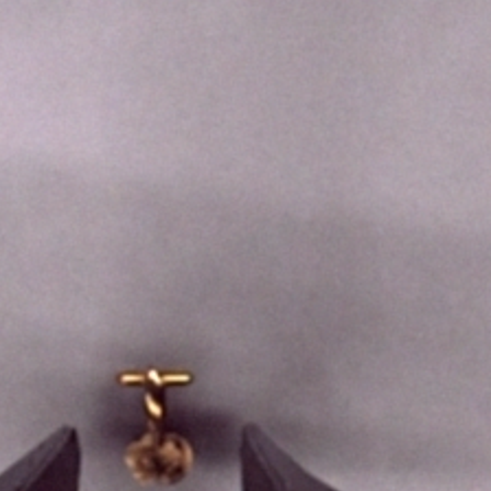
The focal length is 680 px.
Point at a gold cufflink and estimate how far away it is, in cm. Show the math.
Pixel: (158, 448)
Endpoints: (155, 366), (155, 482)
Span in the image = 482 − 366 = 116 px
True span ≈ 2.5 cm
Depth = focal length × true span / span in the image = 680 × 2.5 / 116 = 14.7 cm
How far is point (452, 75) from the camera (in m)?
0.127
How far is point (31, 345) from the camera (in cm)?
15.1
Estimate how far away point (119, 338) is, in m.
0.150
